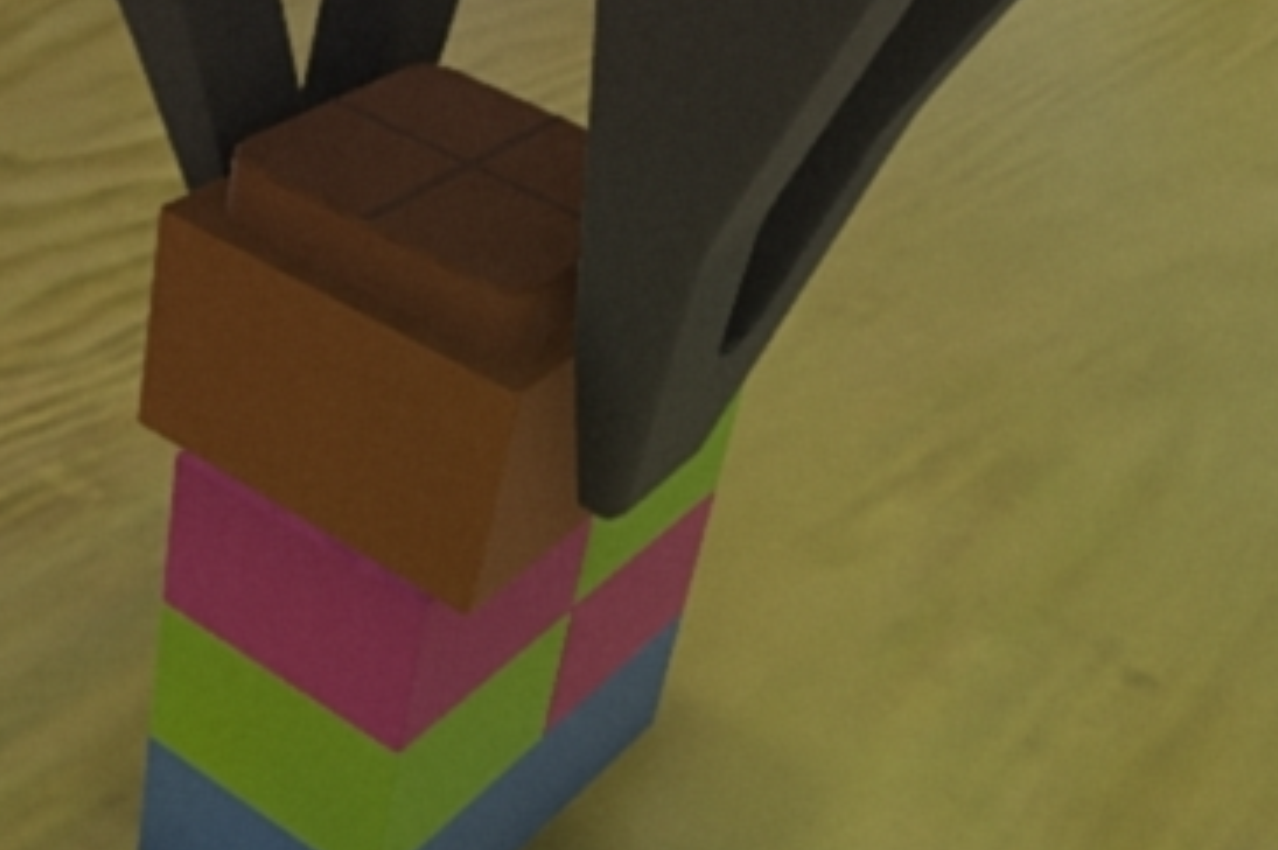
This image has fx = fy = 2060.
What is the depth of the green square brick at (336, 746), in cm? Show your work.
Actual size ≈ 4.1 cm
Opposite edges: (161, 742), (528, 751)
Size in pixels = √((528 − 161)² + (751 − 742)²) = 367 px
Depth = focal length × actual size ÷ size in pixels = 2060 × 4.1 ÷ 367 = 23.0 cm
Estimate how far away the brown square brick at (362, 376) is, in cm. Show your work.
Actual size ≈ 3.6 cm
Opposite edges: (360, 87), (364, 555)
Size in pixels = √((364 − 360)² + (555 − 87)²) = 468 px
Depth = focal length × actual size ÷ size in pixels = 2060 × 3.6 ÷ 468 = 15.8 cm
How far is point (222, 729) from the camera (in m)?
0.218
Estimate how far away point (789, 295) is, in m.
0.156
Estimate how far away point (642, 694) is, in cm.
25.9
